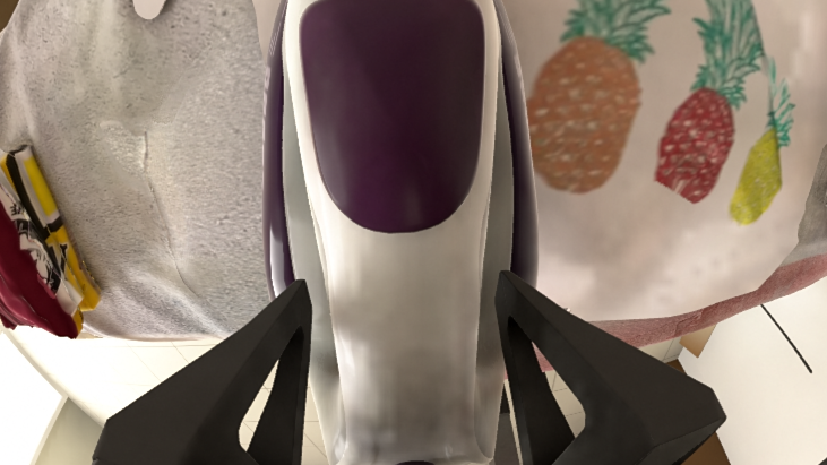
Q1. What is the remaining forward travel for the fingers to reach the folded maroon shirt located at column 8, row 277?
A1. 44 mm

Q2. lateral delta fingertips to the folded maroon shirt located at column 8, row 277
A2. Left: 303 mm

